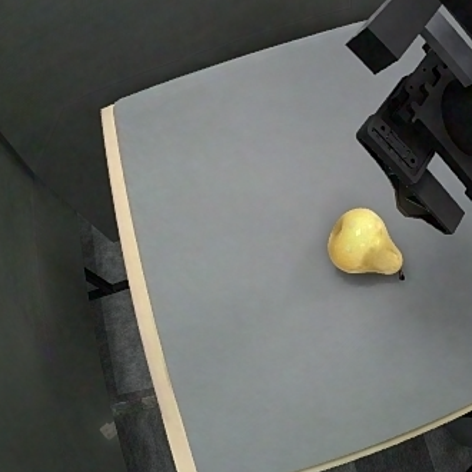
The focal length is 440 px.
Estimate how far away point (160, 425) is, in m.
1.152
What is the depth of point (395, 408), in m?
0.427
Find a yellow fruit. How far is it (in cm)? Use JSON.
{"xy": [372, 252], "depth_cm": 45.6}
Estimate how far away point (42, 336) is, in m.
0.812
